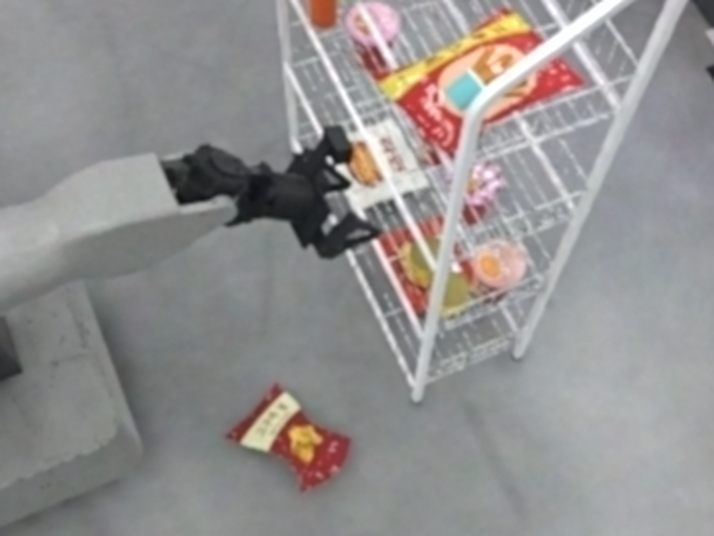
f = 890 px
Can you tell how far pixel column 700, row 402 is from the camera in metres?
1.88 m.

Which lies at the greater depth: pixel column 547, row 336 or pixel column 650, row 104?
Pixel column 650, row 104.

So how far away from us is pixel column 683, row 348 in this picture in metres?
1.94 m.

